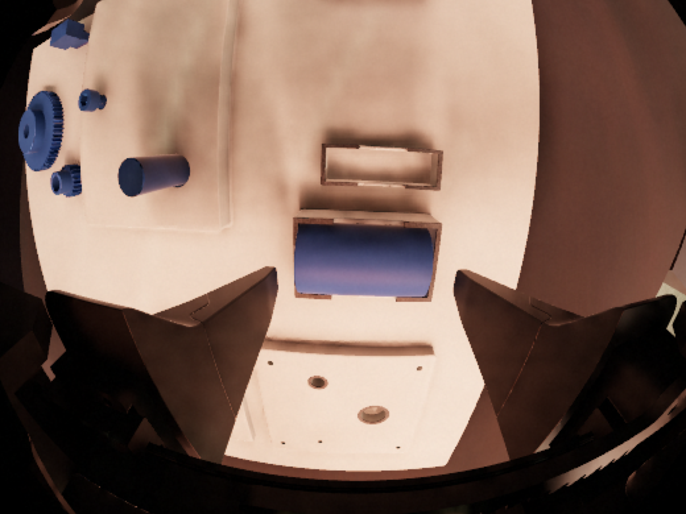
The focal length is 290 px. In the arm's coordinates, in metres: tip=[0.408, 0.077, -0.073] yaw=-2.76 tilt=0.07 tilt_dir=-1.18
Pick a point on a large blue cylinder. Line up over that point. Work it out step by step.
Large blue cylinder: at (410, 266)
Where the gripper would land: (366, 274)
Gap right in the image ≈ 0.018 m
Gap up in the image ≈ 0.004 m
Image right, in the arm's axes = (cos(yaw), sin(yaw)) = (cos(-2.76), sin(-2.76)) = (-0.928, -0.372)
Image up, in the arm's axes = (-sin(yaw), cos(yaw)) = (0.372, -0.928)
Move = gap right × image right + gap up × image up = 0.018 × (-0.928, -0.372) + 0.004 × (0.372, -0.928) = (-0.015, -0.010) m
New position = tip + move = (0.408, 0.077) + (-0.015, -0.010) = (0.393, 0.067) m
Length of the move = √((-0.015)² + (-0.010)²) = 0.018 m
Lined up before moving (within 0.02 m)? 0.018 < 0.02, so yes
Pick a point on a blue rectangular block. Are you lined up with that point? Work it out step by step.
Blue rectangular block: at (74, 33)
Where the gripper would land: (366, 274)
Gap right in the image ≈ -0.186 m
Gap up in the image ≈ 0.141 m
Image right, in the arm's axes = (cos(yaw), sin(yaw)) = (cos(-2.76), sin(-2.76)) = (-0.928, -0.372)
Image up, in the arm's axes = (-sin(yaw), cos(yaw)) = (0.372, -0.928)
Move = gap right × image right + gap up × image up = -0.186 × (-0.928, -0.372) + 0.141 × (0.372, -0.928) = (0.225, -0.062) m
New position = tip + move = (0.408, 0.077) + (0.225, -0.062) = (0.633, 0.015) m
Length of the move = √(0.225² + (-0.062)²) = 0.233 m
Lined up (within 0.02 m)? 0.233 ≥ 0.02, so no
